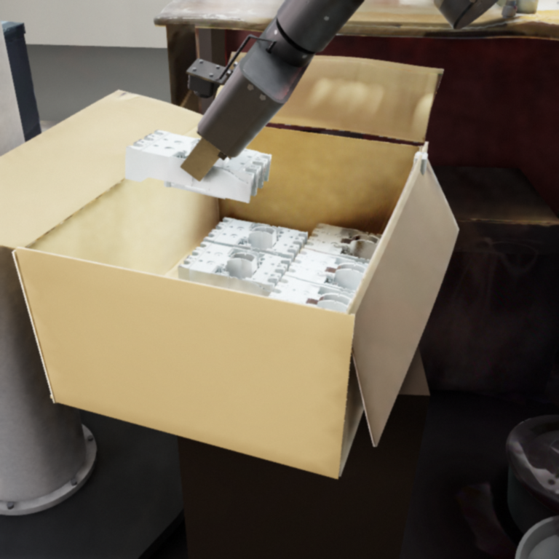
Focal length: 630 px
What's the camera depth reading for the surface at (x=197, y=360)? No need to be exact.
Answer: Around 55 cm
Which lies at a shorter distance from the camera: the surface at (x=436, y=347) or the surface at (x=180, y=516)?
Answer: The surface at (x=180, y=516)
In this picture, how far from the camera is the surface at (x=65, y=295)? No need to be exact.
Answer: Around 56 cm
depth from camera for the surface at (x=199, y=454)
No need to be exact.
Answer: Around 72 cm
From the surface at (x=65, y=295), how far is the surface at (x=173, y=183)? No need to be exact.
Answer: Around 15 cm
Camera distance of the surface at (x=173, y=183)? No need to be exact.
Answer: Around 63 cm
How much distance separates the camera from the surface at (x=238, y=121)? No need to be exact.
Answer: Around 50 cm
How much distance lies between the surface at (x=199, y=454) and the surface at (x=180, y=516), point to point? No need to be exact.
Answer: Around 36 cm
